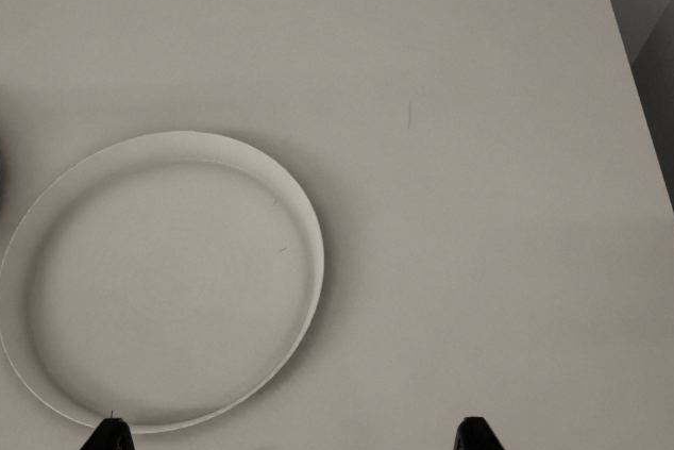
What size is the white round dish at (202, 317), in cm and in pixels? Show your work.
Real span: about 18.7 cm
Opposite edges: (8, 358), (312, 206)
Apparent span = sqrt((312 - 8)^2 + (358 - 206)^2) = 340 px
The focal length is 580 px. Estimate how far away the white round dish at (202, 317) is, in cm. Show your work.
Depth = focal length * real span / apparent span = 580 * 18.7 / 340 = 31.9 cm
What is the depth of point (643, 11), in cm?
58.6
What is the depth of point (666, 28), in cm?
58.0
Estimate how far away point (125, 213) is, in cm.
36.1
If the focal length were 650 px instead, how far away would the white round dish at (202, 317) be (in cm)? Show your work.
Depth = focal length * real span / apparent span = 650 * 18.7 / 340 = 35.8 cm
